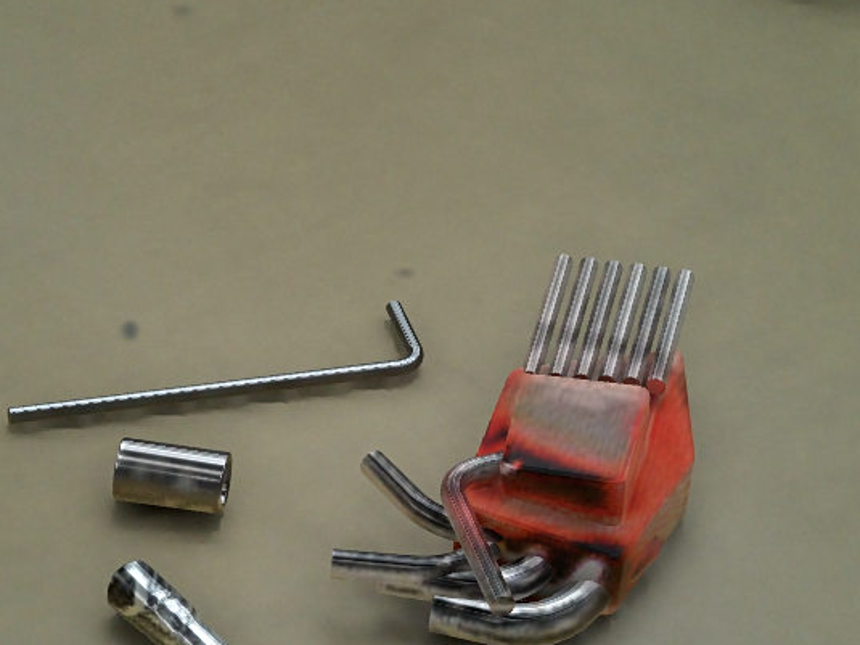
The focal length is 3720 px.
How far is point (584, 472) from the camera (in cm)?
78.4
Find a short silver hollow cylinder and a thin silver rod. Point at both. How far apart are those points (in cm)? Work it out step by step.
Short silver hollow cylinder: pixel (198, 470), depth: about 80.2 cm
Thin silver rod: pixel (153, 399), depth: about 83.6 cm
Gap in the image plane: about 1.9 cm
Depth gap = 83.6 - 80.2 = 3.4 cm
Straight-line distance = sqrt(gap in the image plane^2 + depth gap^2) = sqrt(1.9^2 + 3.4^2) = 3.9 cm
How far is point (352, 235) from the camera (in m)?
0.903
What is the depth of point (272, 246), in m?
0.896
